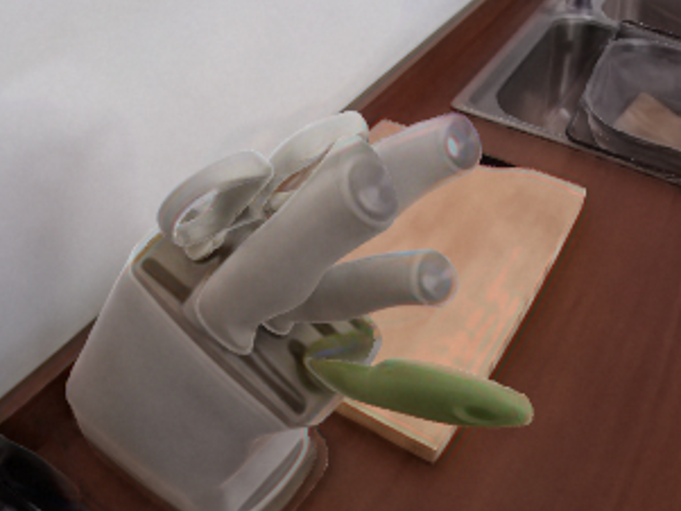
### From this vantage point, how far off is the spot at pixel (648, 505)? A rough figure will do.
0.42 metres.

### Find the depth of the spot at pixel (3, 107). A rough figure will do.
0.35 metres.

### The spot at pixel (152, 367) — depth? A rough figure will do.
0.32 metres.

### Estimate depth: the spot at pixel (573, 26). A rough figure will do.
1.04 metres.

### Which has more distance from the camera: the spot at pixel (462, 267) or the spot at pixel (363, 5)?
The spot at pixel (363, 5).

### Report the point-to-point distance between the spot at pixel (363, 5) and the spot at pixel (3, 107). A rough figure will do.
0.43 metres.

